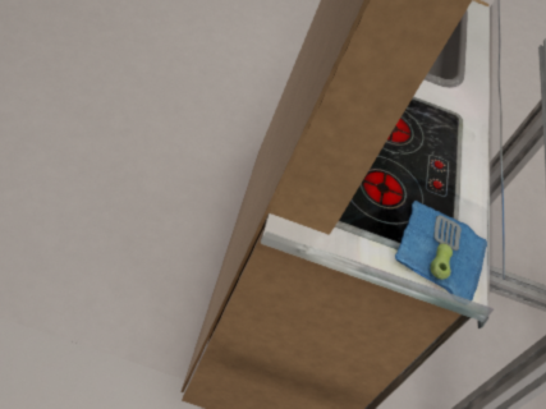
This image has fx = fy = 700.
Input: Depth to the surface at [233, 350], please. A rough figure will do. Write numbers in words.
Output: one hundred two centimetres
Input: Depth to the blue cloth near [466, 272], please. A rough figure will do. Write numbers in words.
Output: eighty-two centimetres
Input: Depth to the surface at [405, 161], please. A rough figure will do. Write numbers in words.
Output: ninety centimetres
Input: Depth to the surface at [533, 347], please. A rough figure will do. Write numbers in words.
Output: ninety-two centimetres
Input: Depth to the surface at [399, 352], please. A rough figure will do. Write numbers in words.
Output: ninety-three centimetres
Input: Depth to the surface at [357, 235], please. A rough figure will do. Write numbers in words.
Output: eighty-one centimetres
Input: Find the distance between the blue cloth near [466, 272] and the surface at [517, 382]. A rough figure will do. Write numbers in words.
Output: twenty-two centimetres
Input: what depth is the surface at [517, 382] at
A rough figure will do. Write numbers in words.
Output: ninety-three centimetres
